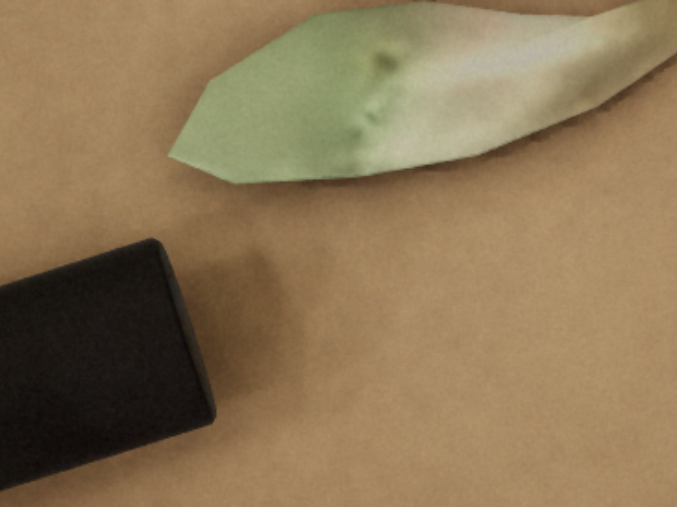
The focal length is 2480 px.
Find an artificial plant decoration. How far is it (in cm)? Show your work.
Location: (400, 82)
Edges: (190, 112), (674, 54)
Span in the image = √((674 − 190)² + (112 − 54)²) = 487 px
True span ≈ 6.5 cm
Depth = focal length × true span / span in the image = 2480 × 6.5 / 487 = 33.1 cm
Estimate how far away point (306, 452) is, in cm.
32.1
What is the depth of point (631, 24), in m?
0.33
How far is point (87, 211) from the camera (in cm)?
33.2
